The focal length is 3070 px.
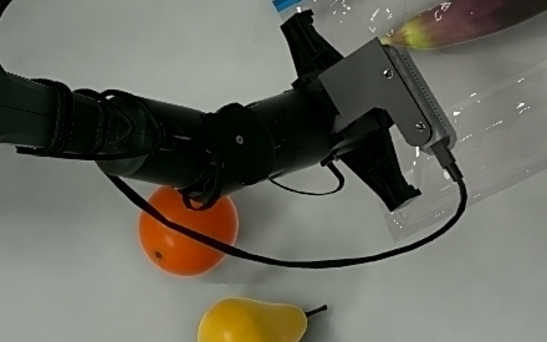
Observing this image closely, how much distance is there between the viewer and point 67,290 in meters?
2.43

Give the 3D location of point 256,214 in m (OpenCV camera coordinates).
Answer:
(-0.013, 0.034, 2.429)

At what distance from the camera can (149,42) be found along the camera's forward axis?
2454 millimetres

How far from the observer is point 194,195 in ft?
7.04

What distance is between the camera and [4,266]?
244.0 cm

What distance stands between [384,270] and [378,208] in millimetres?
50

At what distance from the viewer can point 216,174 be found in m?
2.11

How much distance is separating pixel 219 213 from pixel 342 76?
0.680 feet

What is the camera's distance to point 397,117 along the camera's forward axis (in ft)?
7.20

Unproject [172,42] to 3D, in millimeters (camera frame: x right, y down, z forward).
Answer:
(-81, -102, 2452)

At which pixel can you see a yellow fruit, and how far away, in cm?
[239, 341], 234.5 cm

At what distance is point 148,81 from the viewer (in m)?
2.45

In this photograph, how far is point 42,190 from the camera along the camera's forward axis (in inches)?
96.28
